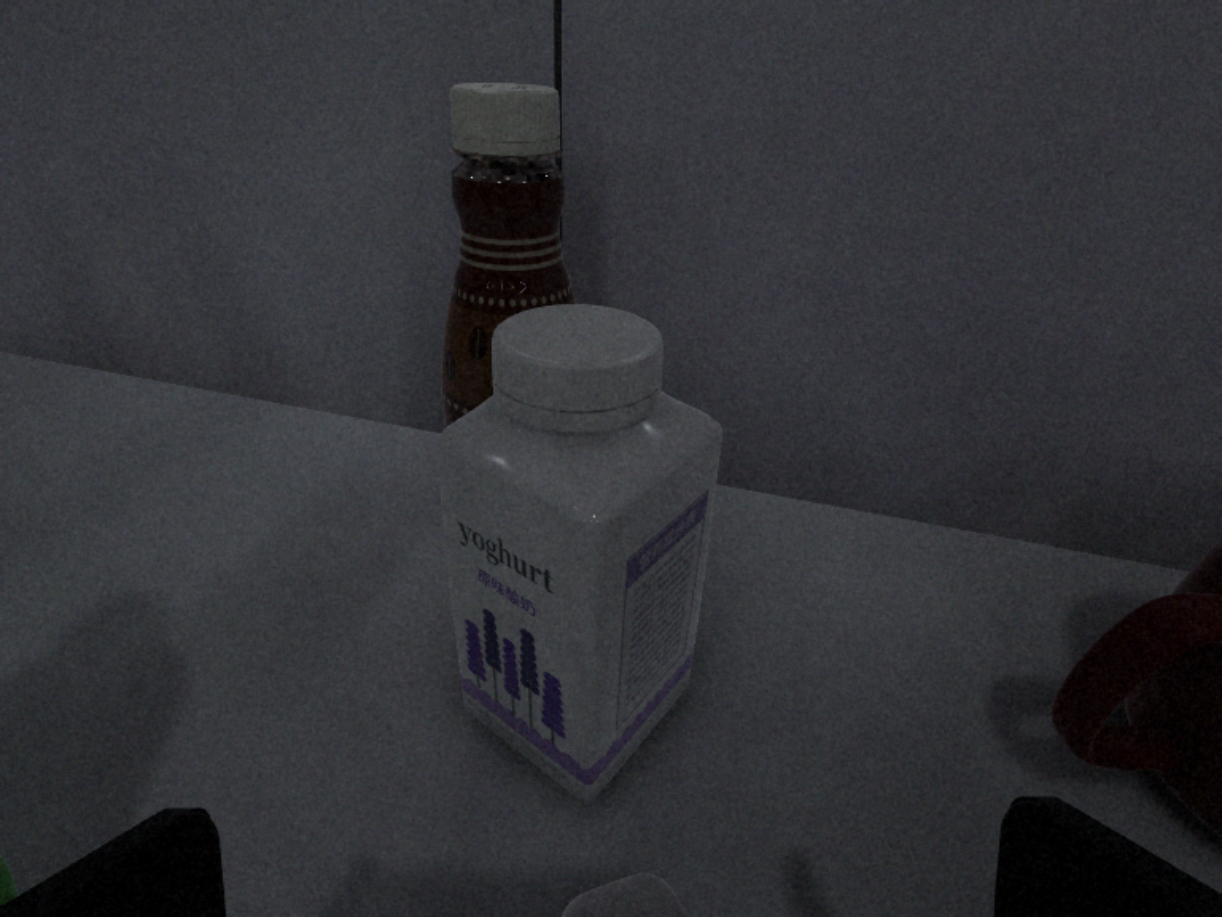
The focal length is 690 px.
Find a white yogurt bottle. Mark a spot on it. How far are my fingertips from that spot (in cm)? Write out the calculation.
Where the fingertips would meet: pixel (609, 865), depth ≈ 8.9 cm
White yogurt bottle: pixel (529, 532), depth ≈ 15.2 cm
Forward = object depth - fingertip depth = 15.2 - 8.9 = 6.3 cm
Right of the fingertips ≈ -1.8 cm
Down from the fingertips ≈ -3.6 cm
Straight-line distance = √(forward² + right² + down²) = √(6.3² + (-1.8)² + (-3.6)²) = 7.5 cm
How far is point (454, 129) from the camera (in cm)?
21.4
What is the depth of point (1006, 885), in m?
0.087
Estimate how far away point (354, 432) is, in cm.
35.5
